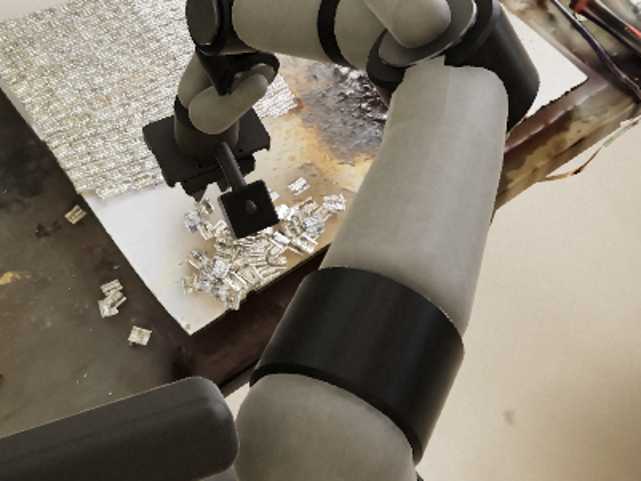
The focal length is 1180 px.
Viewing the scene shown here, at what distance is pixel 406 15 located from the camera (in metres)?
0.67

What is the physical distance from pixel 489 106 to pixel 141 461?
29.2cm

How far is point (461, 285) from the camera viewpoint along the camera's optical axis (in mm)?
571

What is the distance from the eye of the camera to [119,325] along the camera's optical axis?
1132 mm

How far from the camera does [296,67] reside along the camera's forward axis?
1.25 meters

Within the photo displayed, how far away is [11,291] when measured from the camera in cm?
114.1

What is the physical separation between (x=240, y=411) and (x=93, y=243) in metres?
0.67

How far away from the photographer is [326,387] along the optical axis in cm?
51.9

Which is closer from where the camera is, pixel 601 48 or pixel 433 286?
pixel 433 286

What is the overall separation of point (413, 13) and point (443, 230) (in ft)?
0.50

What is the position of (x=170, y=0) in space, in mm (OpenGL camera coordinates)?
(-164, 262, -1285)

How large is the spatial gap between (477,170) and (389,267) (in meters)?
0.09

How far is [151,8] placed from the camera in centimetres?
127.9

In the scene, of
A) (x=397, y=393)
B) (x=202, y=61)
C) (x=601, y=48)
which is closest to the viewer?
(x=397, y=393)

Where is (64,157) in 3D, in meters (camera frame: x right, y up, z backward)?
(-0.256, 0.083, -1.182)

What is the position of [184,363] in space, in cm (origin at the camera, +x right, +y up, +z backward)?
(-12.8, -11.5, -111.8)

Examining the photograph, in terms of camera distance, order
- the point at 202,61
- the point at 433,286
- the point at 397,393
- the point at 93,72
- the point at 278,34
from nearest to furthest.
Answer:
the point at 397,393 < the point at 433,286 < the point at 278,34 < the point at 202,61 < the point at 93,72

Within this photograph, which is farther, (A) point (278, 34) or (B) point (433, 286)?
(A) point (278, 34)

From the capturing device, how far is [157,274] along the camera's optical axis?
113.0cm

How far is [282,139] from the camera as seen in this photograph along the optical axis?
3.971ft

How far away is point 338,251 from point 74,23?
30.51 inches

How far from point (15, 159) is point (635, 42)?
68.3 cm

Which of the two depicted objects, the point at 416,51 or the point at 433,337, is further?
the point at 416,51
